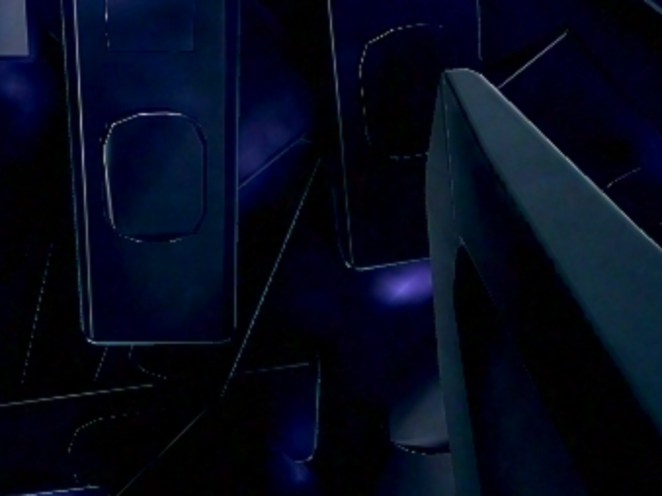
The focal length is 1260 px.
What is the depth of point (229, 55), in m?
0.114
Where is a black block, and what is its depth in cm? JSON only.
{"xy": [125, 120], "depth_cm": 11.6}
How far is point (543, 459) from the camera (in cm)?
9.3
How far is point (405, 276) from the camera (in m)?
0.141
